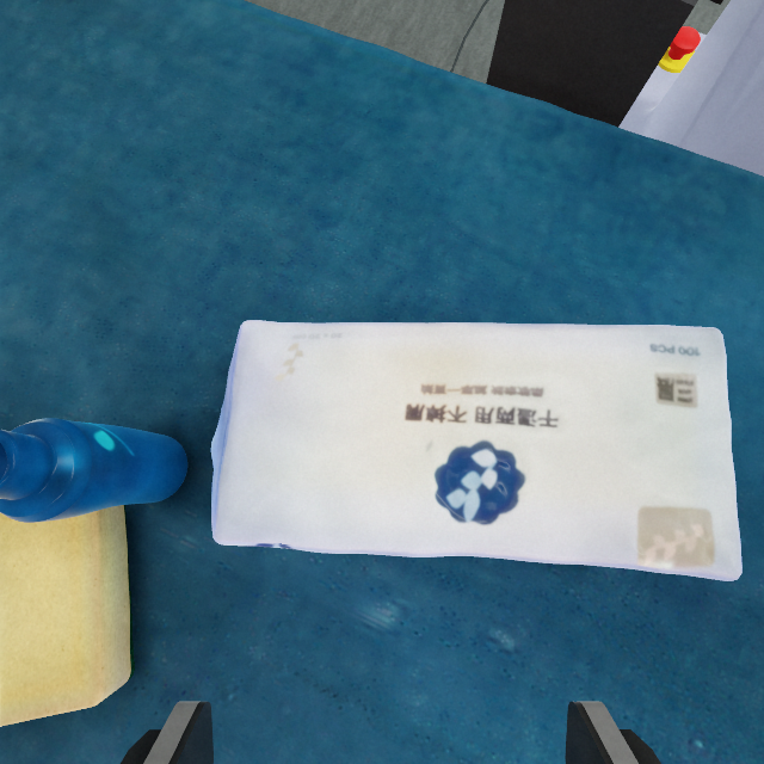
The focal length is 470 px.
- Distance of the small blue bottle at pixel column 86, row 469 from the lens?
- ~18.3 centimeters
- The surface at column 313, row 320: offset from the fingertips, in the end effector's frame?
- Left: 4.5 centimeters, up: 9.9 centimeters, forward: 18.9 centimeters
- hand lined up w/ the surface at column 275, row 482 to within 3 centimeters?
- Nope
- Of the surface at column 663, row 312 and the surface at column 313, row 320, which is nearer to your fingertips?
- The surface at column 313, row 320
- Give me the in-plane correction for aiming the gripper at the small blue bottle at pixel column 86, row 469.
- Left: 11.8 centimeters, up: 4.1 centimeters
